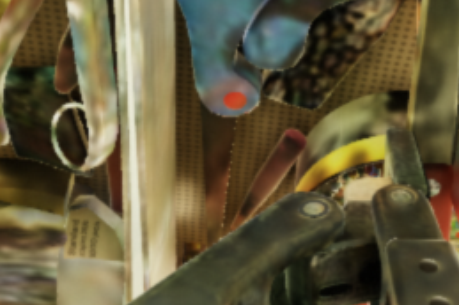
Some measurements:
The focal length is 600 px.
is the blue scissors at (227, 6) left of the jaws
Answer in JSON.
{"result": true}
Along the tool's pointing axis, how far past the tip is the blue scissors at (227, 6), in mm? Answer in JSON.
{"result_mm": 28}
